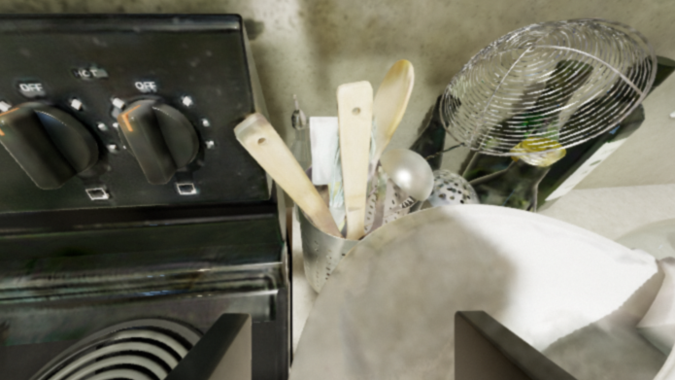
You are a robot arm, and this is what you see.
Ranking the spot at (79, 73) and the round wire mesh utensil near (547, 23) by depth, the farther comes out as the round wire mesh utensil near (547, 23).
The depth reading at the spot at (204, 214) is 296 millimetres.
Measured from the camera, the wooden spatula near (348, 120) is 203 millimetres away.
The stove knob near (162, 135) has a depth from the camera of 177 millimetres.
